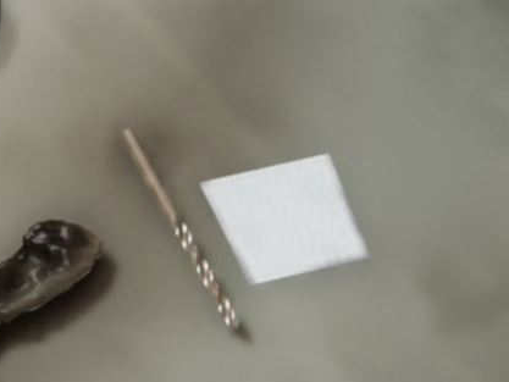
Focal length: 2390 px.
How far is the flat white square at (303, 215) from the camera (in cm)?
57.4
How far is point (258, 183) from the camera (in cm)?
56.3
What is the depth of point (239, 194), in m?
0.56
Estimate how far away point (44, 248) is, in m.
0.55
